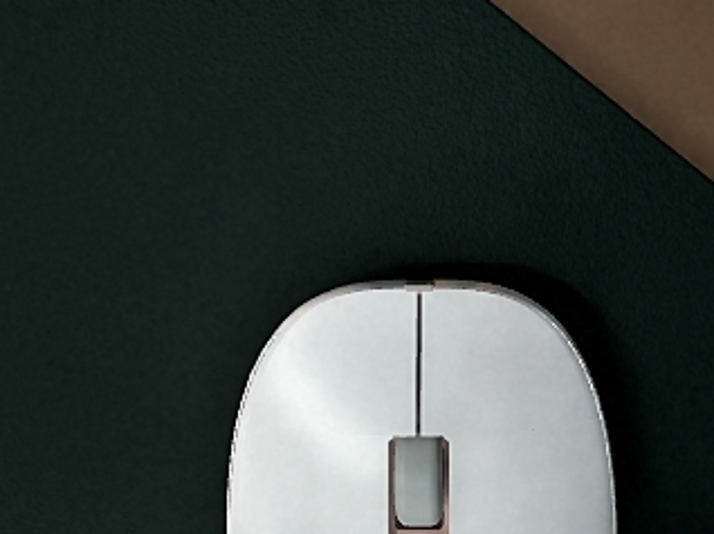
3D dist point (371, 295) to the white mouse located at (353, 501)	1.1 inches
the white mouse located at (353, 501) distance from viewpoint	3.2 inches
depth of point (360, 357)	3.2 inches
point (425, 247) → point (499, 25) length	1.5 inches
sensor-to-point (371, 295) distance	3.1 inches
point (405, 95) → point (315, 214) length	1.0 inches
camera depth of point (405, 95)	3.2 inches
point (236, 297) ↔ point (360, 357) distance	1.1 inches
